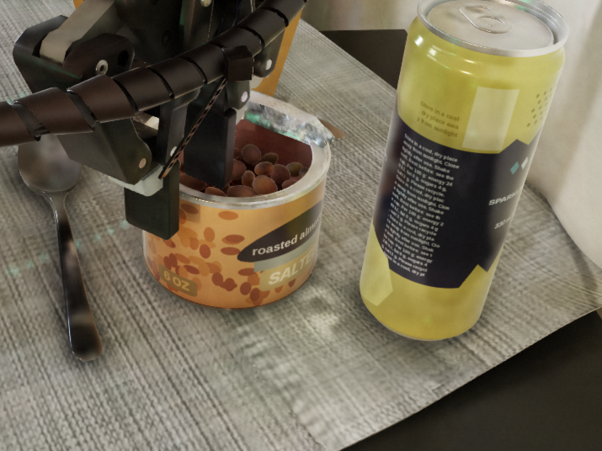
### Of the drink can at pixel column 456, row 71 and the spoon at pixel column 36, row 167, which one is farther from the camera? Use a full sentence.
Checking the spoon at pixel column 36, row 167 against the drink can at pixel column 456, row 71, the farther from the camera turns out to be the spoon.

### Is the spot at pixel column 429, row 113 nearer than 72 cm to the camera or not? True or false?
True.

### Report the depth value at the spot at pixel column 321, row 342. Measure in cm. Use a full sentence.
The distance between the lens and the spot at pixel column 321, row 342 is 35.6 cm.

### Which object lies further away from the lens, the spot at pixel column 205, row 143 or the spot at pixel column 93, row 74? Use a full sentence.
Between the spot at pixel column 205, row 143 and the spot at pixel column 93, row 74, the greater distance from the camera belongs to the spot at pixel column 205, row 143.

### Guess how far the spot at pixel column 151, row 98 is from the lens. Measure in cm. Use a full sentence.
Relative to the camera, the spot at pixel column 151, row 98 sits at a depth of 21.9 cm.

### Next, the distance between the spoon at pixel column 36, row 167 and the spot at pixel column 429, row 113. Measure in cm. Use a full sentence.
Measured point to point, the spoon at pixel column 36, row 167 and the spot at pixel column 429, row 113 are 23.1 cm apart.

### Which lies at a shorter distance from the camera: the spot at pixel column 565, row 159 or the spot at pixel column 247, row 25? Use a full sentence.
In this photo, of the spot at pixel column 565, row 159 and the spot at pixel column 247, row 25, the one closer to the camera is the spot at pixel column 247, row 25.

